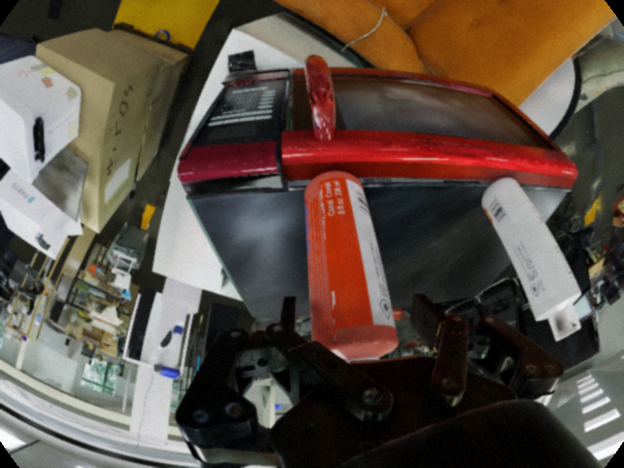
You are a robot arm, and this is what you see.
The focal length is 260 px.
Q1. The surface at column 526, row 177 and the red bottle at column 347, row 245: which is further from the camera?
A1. The surface at column 526, row 177.

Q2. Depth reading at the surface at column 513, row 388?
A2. 2.5 inches.

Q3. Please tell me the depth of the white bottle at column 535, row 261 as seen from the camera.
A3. 6.2 inches.

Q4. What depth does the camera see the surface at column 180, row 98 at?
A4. 52.6 inches.

